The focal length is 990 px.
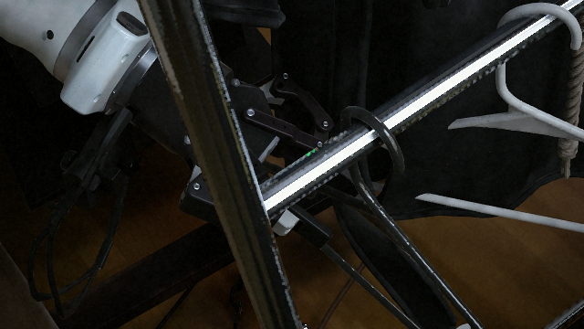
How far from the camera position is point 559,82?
76.5 cm

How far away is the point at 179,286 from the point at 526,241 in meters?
0.54

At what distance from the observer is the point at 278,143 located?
2.405ft

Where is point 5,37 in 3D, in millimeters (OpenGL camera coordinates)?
(-204, 91, -707)

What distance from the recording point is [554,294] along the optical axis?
4.841ft

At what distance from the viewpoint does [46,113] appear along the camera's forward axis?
5.225 feet

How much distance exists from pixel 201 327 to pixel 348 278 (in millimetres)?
241

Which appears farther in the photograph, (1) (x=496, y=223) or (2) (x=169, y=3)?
(1) (x=496, y=223)

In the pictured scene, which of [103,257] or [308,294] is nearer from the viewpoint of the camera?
[103,257]

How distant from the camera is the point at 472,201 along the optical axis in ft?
2.78

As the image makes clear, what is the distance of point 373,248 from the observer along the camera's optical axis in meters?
0.89

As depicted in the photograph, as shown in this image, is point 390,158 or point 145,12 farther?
point 390,158

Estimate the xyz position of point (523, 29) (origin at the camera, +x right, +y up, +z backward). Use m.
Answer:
(0.143, 0.083, -0.613)

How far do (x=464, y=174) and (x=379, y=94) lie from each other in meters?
0.11

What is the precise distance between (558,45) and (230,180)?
31.8 cm

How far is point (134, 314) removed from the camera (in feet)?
4.77

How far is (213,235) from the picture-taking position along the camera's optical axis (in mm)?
1498
